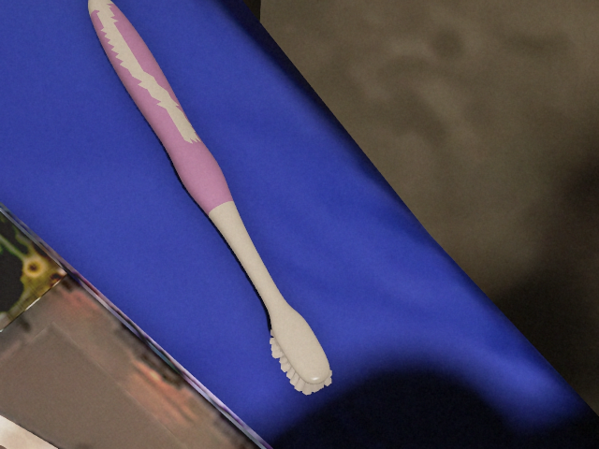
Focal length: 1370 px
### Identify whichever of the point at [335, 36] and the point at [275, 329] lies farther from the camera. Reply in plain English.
The point at [335, 36] is more distant.

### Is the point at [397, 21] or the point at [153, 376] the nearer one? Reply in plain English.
The point at [153, 376] sits closer.

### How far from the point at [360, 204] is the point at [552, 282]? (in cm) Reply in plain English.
Roughly 83.3 cm.

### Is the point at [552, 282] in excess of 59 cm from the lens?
Yes.

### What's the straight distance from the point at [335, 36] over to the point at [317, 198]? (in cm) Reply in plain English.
Close to 91.9 cm.

